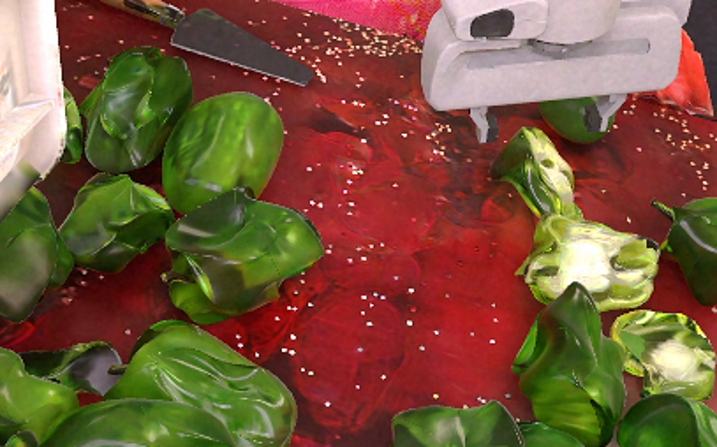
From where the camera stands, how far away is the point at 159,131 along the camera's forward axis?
2.747ft

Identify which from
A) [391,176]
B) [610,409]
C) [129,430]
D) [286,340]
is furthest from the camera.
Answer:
[391,176]

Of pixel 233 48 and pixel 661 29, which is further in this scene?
pixel 233 48

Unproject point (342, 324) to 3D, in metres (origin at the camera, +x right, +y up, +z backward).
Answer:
(-0.012, -0.074, -0.784)

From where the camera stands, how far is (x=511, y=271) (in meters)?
0.862

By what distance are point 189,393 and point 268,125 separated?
0.277 m

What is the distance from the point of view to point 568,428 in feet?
2.387

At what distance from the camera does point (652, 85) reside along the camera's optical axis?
2.775 ft

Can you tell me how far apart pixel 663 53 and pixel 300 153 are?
30.8 cm

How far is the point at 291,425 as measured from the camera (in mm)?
653

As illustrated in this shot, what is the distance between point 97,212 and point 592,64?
0.389 m

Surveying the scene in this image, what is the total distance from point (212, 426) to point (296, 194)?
31.6 centimetres

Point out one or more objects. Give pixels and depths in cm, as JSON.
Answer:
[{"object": "small green pepper", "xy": [113, 229], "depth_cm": 74.5}, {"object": "dented green pepper", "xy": [251, 247], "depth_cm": 73.2}, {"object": "cut green pepper", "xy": [554, 187], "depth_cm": 87.5}]

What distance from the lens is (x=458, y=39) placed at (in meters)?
0.774

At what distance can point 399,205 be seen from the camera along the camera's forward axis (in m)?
0.895

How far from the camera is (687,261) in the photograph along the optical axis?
33.91 inches

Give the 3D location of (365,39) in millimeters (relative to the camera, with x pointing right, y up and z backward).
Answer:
(7, 184, -1069)

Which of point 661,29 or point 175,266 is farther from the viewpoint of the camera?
point 661,29
